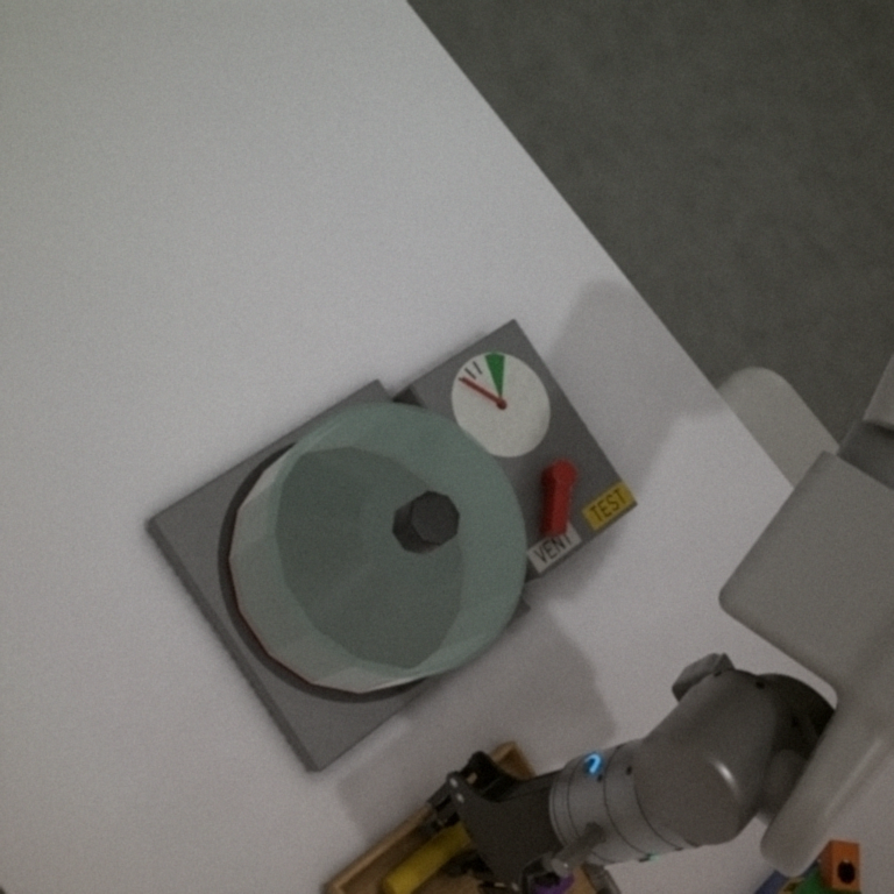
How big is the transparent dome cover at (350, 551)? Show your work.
True size ≈ 17.8 cm
Edge pixels: (230, 581), (520, 509)
Size in pixels = √((520 - 230)² + (581 - 509)²) = 299 px
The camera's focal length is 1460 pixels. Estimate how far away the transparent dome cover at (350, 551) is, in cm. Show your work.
Distance from the camera = focal length × true size / size in pixels = 1460 × 17.8 / 299 = 86.9 cm
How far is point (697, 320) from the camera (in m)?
2.053
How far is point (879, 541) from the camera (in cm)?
65.5
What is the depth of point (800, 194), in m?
2.199
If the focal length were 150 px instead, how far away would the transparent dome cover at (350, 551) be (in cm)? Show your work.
Distance from the camera = focal length × true size / size in pixels = 150 × 17.8 / 299 = 8.9 cm
